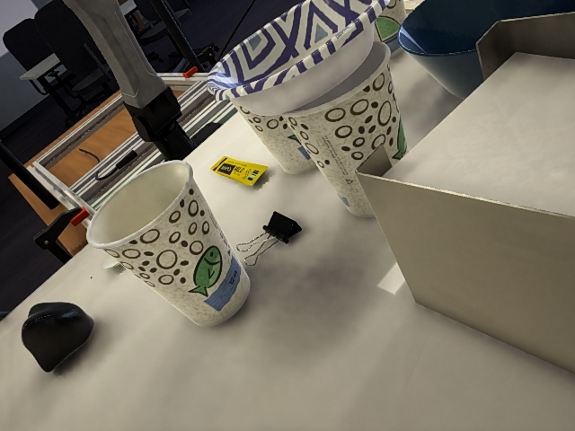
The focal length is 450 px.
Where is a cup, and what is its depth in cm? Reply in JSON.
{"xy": [177, 246], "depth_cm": 30.7}
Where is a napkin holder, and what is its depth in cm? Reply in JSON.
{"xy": [498, 259], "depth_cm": 19.5}
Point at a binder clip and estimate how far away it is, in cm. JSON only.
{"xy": [289, 226], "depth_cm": 39.2}
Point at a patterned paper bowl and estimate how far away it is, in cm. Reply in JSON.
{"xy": [286, 46], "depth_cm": 38.2}
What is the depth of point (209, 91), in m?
0.323
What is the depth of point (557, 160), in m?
0.201
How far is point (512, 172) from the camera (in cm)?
20.6
